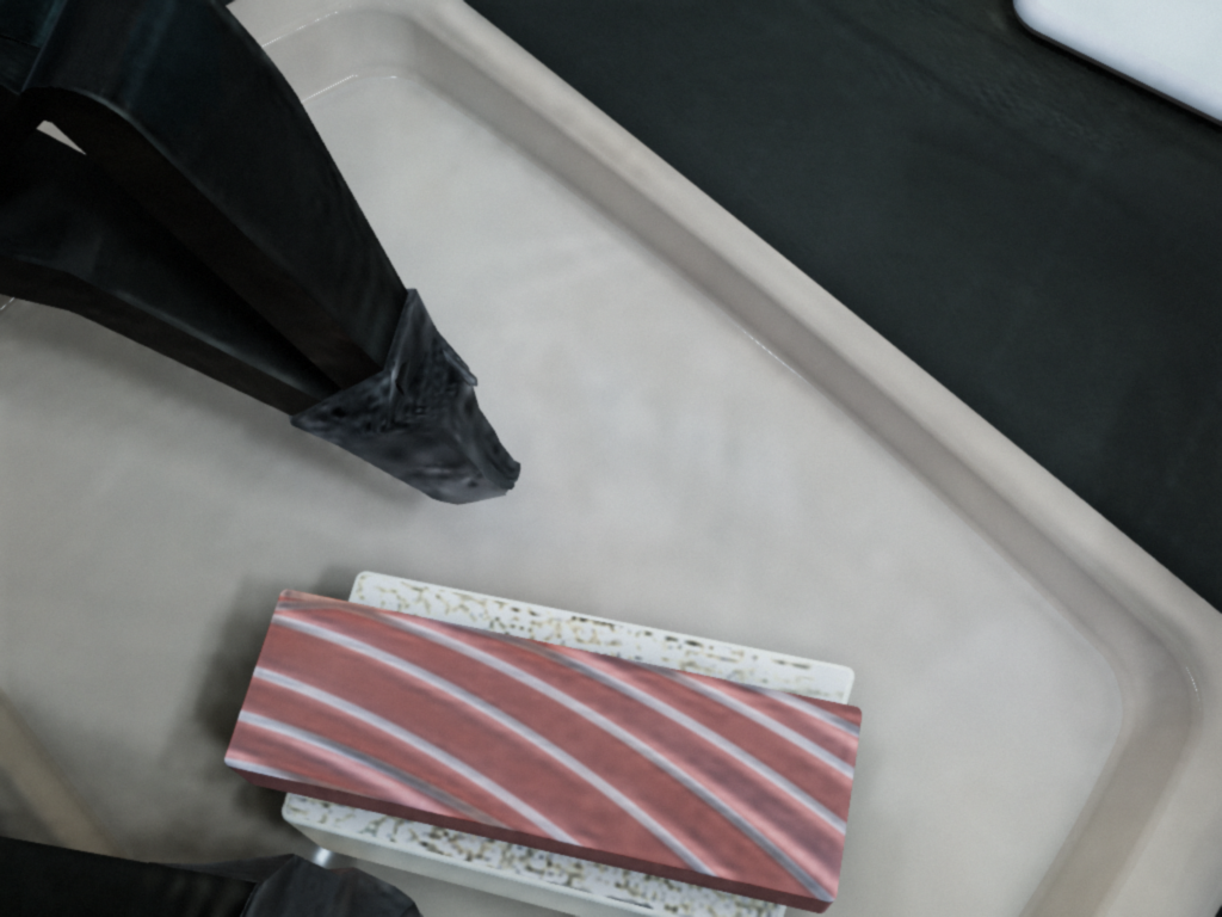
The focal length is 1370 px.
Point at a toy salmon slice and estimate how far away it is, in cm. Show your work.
Position in the image: (661, 800)
Edges: (251, 676), (848, 812)
Apparent span = sqrt((848 - 251)^2 + (812 - 676)^2) = 612 px
Physical span ≈ 7.6 cm
Distance from the camera = focal length * physical span / apparent span = 1370 * 7.6 / 612 = 17.0 cm
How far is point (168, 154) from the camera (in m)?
0.136
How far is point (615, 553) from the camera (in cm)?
21.8
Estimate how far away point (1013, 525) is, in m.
0.213
